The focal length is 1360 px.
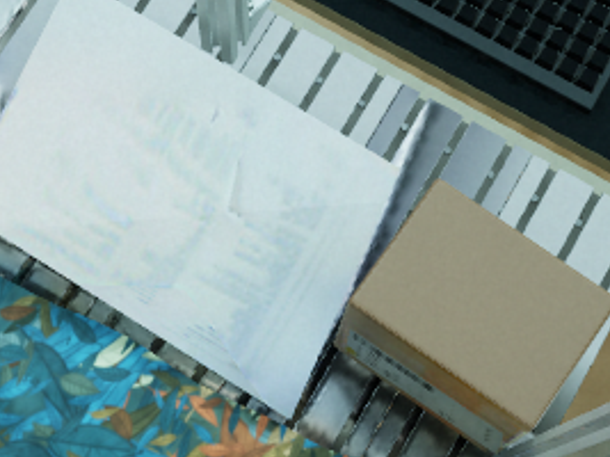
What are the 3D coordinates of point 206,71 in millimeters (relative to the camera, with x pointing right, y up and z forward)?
(-76, 121, 1054)

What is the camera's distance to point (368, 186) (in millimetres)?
1034

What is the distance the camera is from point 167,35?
1061 mm

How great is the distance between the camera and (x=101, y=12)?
1064 millimetres

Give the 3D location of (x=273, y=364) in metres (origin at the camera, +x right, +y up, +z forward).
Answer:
(-0.024, -0.102, 1.018)

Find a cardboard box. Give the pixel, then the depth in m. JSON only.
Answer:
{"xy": [442, 282], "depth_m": 0.914}

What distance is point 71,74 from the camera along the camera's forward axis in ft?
3.439

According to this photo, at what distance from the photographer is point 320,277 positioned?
1.024 m

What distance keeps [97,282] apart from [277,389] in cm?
15.7

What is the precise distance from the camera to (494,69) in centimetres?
115.3

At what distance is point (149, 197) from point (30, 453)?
0.696ft

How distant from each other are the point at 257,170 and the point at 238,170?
0.014 metres

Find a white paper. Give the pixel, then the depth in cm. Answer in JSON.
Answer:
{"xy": [252, 243], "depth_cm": 102.2}

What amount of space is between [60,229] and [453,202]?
296 millimetres

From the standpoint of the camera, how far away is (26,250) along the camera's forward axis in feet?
3.318

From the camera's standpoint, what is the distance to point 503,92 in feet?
3.766
